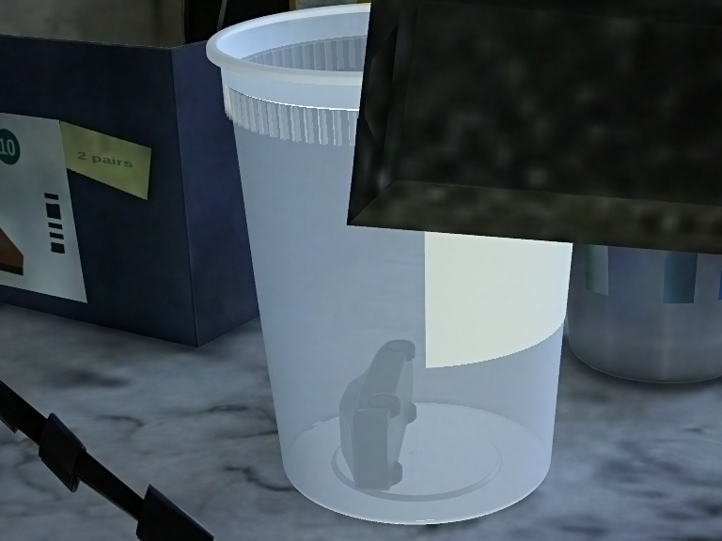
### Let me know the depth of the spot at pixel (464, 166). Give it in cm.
21.6cm.

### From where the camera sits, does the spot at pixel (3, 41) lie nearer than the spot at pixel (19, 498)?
No.

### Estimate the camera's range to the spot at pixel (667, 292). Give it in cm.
Looks like 47.5cm.

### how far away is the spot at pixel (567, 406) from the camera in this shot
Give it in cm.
Close to 48.0cm.

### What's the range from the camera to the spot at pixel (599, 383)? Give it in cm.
49.7cm from the camera.

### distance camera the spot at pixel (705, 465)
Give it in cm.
Estimated at 43.5cm.

